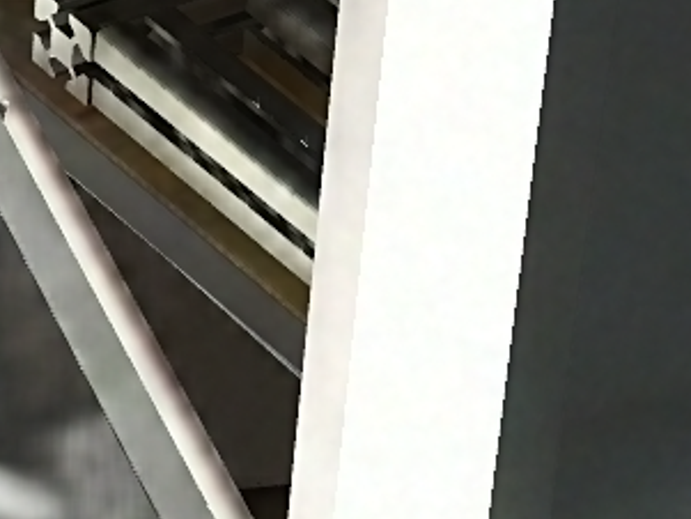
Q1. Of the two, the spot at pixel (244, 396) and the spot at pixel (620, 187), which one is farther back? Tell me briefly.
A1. It's the spot at pixel (244, 396).

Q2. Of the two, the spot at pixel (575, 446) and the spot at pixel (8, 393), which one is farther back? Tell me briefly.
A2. It's the spot at pixel (8, 393).

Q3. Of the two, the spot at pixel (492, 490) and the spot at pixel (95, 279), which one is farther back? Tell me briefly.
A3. It's the spot at pixel (95, 279).

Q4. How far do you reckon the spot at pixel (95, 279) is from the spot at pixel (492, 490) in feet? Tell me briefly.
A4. I'd say 2.5 ft.

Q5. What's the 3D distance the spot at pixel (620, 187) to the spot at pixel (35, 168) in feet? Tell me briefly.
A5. approx 3.0 ft

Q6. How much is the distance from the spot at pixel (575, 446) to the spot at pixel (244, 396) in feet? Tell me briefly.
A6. Straight line: 6.6 ft.

